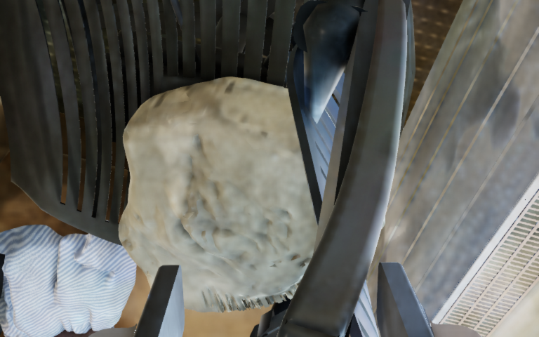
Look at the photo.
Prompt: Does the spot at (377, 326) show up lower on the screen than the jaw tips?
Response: Yes.

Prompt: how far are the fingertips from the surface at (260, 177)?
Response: About 37.2 centimeters.

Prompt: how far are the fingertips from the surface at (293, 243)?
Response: About 41.6 centimeters.

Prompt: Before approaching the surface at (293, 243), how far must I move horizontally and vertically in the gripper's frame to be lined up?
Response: Right by 2.1 centimeters, then down by 18.3 centimeters.

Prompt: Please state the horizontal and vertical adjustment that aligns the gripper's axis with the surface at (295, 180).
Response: Right by 2.2 centimeters, then down by 10.5 centimeters.

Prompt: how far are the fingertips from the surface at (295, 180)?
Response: About 37.1 centimeters.

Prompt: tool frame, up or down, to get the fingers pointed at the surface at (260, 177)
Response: Down.

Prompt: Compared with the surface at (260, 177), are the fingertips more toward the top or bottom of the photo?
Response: Bottom.

